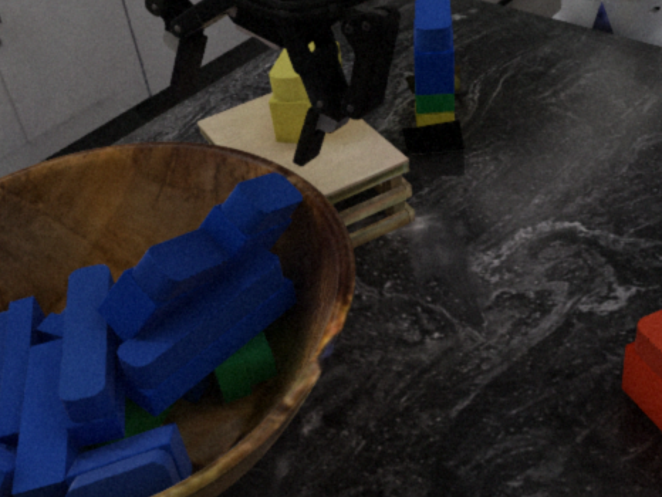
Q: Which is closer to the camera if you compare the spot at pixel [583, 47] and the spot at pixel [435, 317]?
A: the spot at pixel [435, 317]
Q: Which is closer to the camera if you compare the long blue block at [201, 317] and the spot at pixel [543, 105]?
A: the long blue block at [201, 317]
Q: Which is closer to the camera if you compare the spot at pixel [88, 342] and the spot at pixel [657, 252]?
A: the spot at pixel [88, 342]
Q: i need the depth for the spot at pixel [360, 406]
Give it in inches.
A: 24.3 inches
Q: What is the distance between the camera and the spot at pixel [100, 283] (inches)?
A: 24.8 inches
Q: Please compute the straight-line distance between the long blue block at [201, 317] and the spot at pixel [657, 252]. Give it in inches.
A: 13.1 inches
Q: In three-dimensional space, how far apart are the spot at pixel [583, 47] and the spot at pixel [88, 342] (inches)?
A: 22.6 inches
